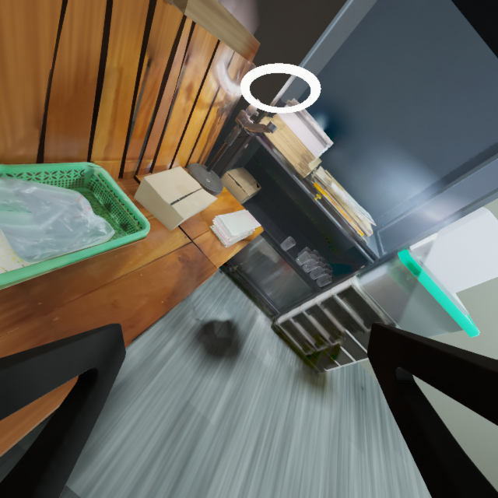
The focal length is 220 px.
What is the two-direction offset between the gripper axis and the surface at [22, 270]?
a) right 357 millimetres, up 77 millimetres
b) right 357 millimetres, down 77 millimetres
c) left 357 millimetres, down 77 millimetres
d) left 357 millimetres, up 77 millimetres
c)
